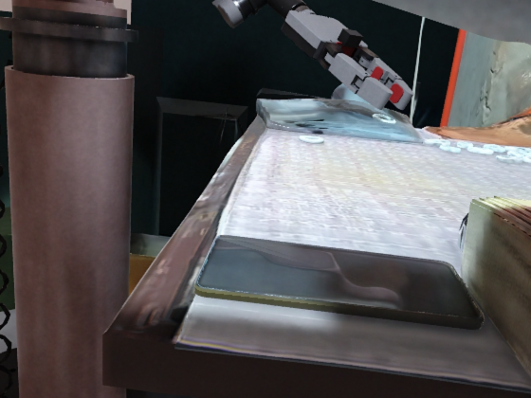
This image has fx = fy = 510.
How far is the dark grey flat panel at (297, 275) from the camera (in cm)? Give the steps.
True size ≈ 16.5 cm
Edge pixels: (203, 264), (473, 297)
Size in pixels = √((473 - 203)² + (297 - 264)²) = 272 px
Depth = focal length · true size / size in pixels = 510 · 16.5 / 272 = 30.9 cm
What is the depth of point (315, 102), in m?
1.05
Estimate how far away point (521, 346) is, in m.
0.26
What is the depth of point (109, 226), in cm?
67.9
